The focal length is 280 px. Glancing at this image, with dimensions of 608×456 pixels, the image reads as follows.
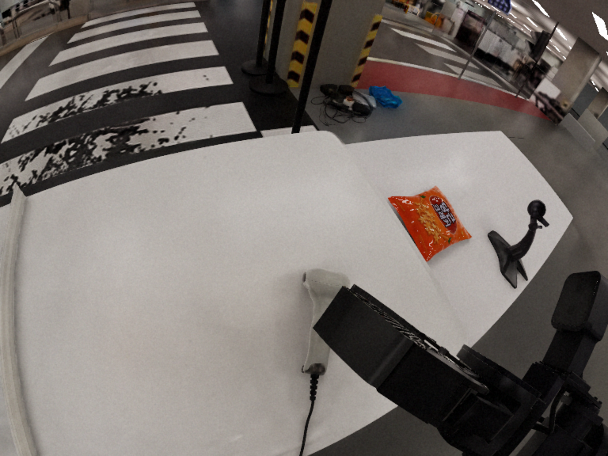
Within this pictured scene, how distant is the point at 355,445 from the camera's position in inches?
34.43

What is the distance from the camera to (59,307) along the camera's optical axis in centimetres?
31.2

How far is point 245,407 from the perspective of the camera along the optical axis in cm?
31.3

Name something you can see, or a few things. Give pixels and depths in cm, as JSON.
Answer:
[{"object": "orange snack bag", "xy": [423, 210], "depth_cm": 57.1}, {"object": "black scanner stand", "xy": [520, 248], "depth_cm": 57.6}, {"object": "divider bar", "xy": [8, 329], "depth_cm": 24.3}]

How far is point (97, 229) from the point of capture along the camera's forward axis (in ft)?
1.32

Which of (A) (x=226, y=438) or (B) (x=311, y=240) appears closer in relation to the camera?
(A) (x=226, y=438)

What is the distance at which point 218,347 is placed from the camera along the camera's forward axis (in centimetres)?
35.2

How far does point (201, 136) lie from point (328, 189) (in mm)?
1421

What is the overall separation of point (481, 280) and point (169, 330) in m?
0.66

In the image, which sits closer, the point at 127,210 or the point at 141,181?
the point at 127,210

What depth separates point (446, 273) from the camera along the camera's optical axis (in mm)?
556

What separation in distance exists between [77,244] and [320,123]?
188.9cm

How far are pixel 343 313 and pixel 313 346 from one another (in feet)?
0.78

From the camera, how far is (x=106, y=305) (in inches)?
13.42

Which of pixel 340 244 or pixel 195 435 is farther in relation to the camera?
pixel 340 244

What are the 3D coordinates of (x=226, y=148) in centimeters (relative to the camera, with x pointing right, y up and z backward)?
(-16.8, 17.4, -57.2)

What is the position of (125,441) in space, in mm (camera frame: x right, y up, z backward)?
(-243, -290, -240)

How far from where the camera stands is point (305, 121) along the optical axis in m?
1.97
